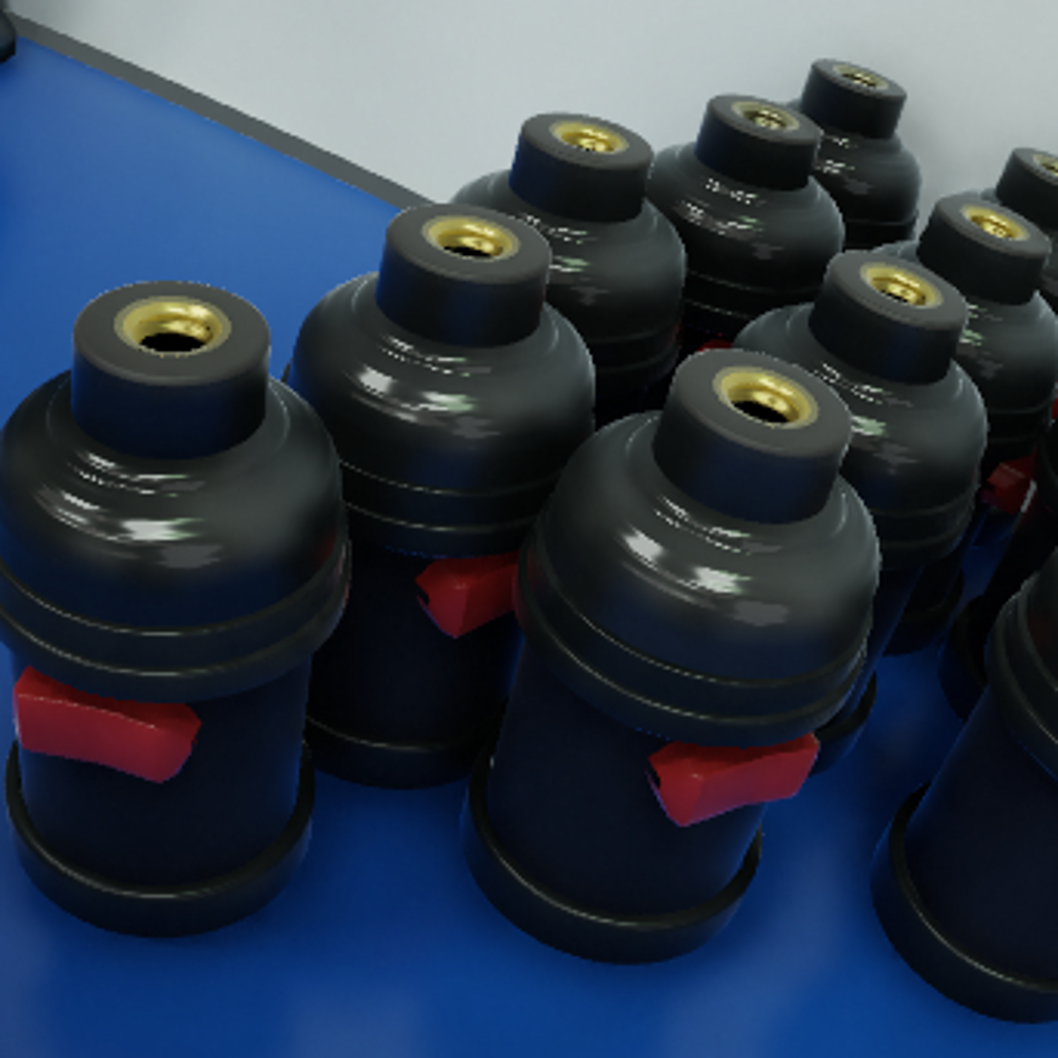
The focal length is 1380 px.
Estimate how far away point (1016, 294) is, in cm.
19.5
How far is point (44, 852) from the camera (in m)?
0.155
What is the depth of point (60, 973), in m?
0.153
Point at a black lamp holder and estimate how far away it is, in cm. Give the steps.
Pixel: (643, 800)
Opposite edges: (515, 574), (813, 729)
Apparent size = √((813 - 515)² + (729 - 574)²) = 336 px
Physical size ≈ 3.7 cm
Distance = focal length · physical size / apparent size = 1380 · 3.7 / 336 = 15.2 cm
